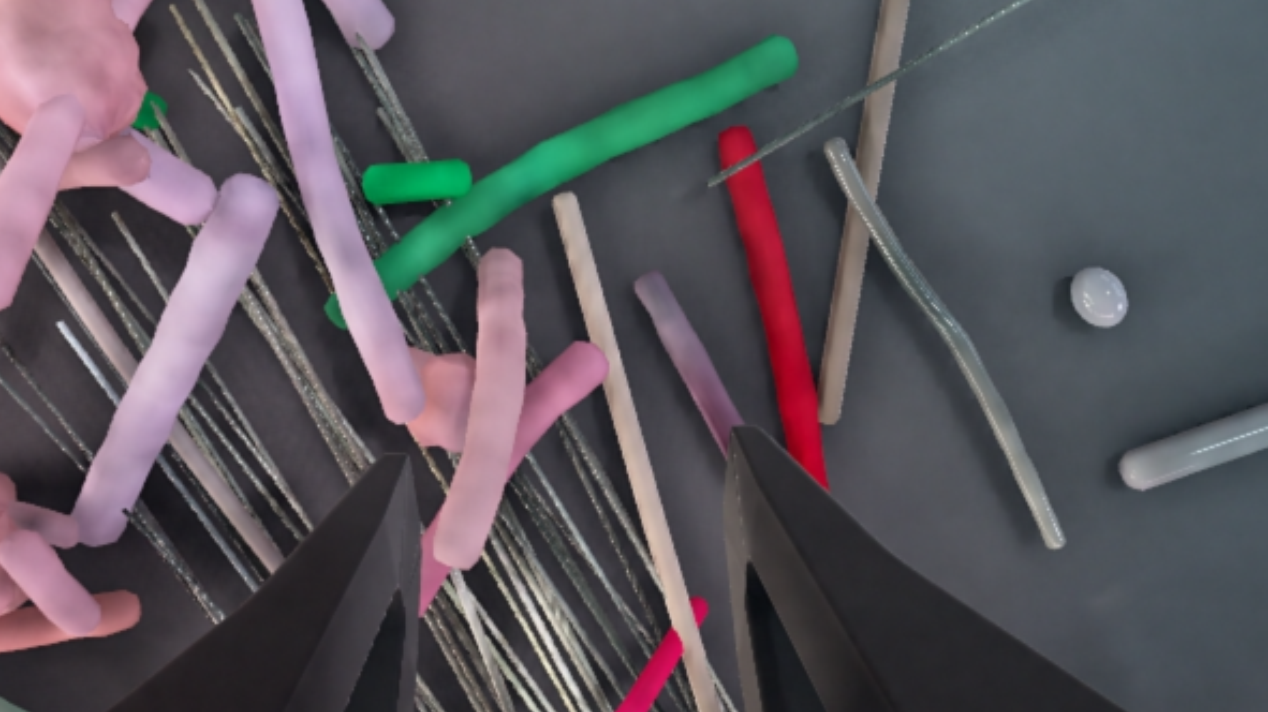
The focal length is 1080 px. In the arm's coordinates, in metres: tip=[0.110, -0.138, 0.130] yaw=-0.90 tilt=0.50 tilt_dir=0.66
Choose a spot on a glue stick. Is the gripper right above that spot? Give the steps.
Glue stick: pixel (1234, 429)
Where the gripper would land: (568, 398)
Gap right in the picture ~ 0.118 m
Gap up in the picture ~ -0.012 m
Picture right, in the arm's axes = (cos(yaw), sin(yaw)) = (cos(-0.90), sin(-0.90)) = (0.622, -0.783)
Picture up, in the arm's axes = (-sin(yaw), cos(yaw)) = (0.783, 0.622)
Move = gap right * picture right + gap up * picture up = 0.118 * (0.622, -0.783) + (-0.012) * (0.783, 0.622) = (0.064, -0.100) m
New position = tip + move = (0.110, -0.138) + (0.064, -0.100) = (0.174, -0.238) m
Length of the move = sqrt(0.064**2 + (-0.100)**2) = 0.119 m
Lined up (within 0.02 m)? 0.119 >= 0.02, so no
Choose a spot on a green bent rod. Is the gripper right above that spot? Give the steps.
Green bent rod: pixel (777, 56)
Where the gripper would land: (568, 398)
Gap right in the picture ~ 0.036 m
Gap up in the picture ~ 0.054 m
Picture right, in the arm's axes = (cos(yaw), sin(yaw)) = (cos(-0.90), sin(-0.90)) = (0.622, -0.783)
Picture up, in the arm's axes = (-sin(yaw), cos(yaw)) = (0.783, 0.622)
Move = gap right * picture right + gap up * picture up = 0.036 * (0.622, -0.783) + 0.054 * (0.783, 0.622) = (0.065, 0.005) m
New position = tip + move = (0.110, -0.138) + (0.065, 0.005) = (0.175, -0.133) m
Length of the move = sqrt(0.065**2 + 0.005**2) = 0.065 m
Lined up (within 0.02 m)? 0.065 >= 0.02, so no
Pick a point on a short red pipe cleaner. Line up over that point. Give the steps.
Short red pipe cleaner: pixel (801, 449)
Where the gripper would land: (568, 398)
Gap right in the picture ~ 0.041 m
Gap up in the picture ~ -0.013 m
Picture right, in the arm's axes = (cos(yaw), sin(yaw)) = (cos(-0.90), sin(-0.90)) = (0.622, -0.783)
Picture up, in the arm's axes = (-sin(yaw), cos(yaw)) = (0.783, 0.622)
Move = gap right * picture right + gap up * picture up = 0.041 * (0.622, -0.783) + (-0.013) * (0.783, 0.622) = (0.015, -0.040) m
New position = tip + move = (0.110, -0.138) + (0.015, -0.040) = (0.125, -0.178) m
Length of the move = sqrt(0.015**2 + (-0.040)**2) = 0.043 m
Already lined up (within 0.02 m)? 0.043 >= 0.02, so no
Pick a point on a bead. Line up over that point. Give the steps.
Bead: pixel (1090, 286)
Where the gripper would land: (568, 398)
Gap right in the picture ~ 0.091 m
Gap up in the picture ~ 0.015 m
Picture right, in the arm's axes = (cos(yaw), sin(yaw)) = (cos(-0.90), sin(-0.90)) = (0.622, -0.783)
Picture up, in the arm's axes = (-sin(yaw), cos(yaw)) = (0.783, 0.622)
Move = gap right * picture right + gap up * picture up = 0.091 * (0.622, -0.783) + 0.015 * (0.783, 0.622) = (0.068, -0.062) m
New position = tip + move = (0.110, -0.138) + (0.068, -0.062) = (0.178, -0.200) m
Length of the move = sqrt(0.068**2 + (-0.062)**2) = 0.092 m
Already lined up (within 0.02 m)? 0.092 >= 0.02, so no
